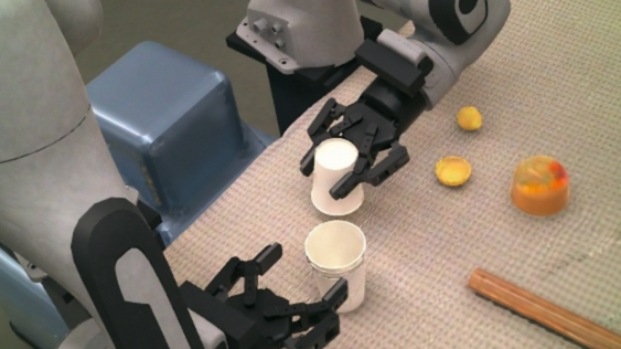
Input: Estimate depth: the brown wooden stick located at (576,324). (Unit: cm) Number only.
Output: 91.5
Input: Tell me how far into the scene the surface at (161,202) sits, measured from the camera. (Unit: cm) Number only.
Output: 130.1
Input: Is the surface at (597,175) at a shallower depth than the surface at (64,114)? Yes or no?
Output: no
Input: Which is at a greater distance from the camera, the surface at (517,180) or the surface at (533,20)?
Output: surface at (533,20)
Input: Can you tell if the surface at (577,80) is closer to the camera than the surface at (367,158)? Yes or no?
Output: no
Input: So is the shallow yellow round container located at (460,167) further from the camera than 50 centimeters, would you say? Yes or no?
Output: yes
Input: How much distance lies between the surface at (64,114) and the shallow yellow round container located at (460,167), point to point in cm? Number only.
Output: 69.1
